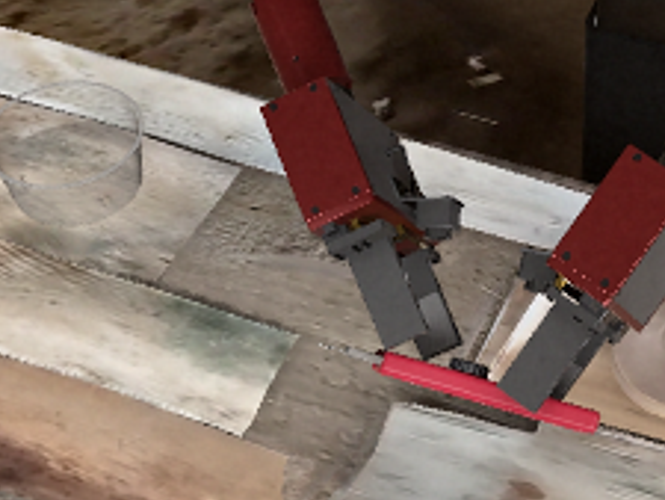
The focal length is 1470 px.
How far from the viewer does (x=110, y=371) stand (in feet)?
3.760

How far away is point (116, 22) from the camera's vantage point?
2661 mm

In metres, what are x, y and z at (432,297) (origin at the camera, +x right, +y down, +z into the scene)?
(0.065, 0.030, 0.951)

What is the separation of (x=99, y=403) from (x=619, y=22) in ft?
1.906

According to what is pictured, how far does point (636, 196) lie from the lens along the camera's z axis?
2.643 feet

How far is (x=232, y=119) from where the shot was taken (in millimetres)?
1328

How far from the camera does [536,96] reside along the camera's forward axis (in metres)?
2.461

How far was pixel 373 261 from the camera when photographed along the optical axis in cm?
88.3

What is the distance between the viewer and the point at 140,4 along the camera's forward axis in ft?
8.827

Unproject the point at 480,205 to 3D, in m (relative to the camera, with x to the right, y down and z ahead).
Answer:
(0.123, -0.038, 1.229)

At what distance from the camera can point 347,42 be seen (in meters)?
2.584

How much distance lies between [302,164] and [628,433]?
13.68 inches

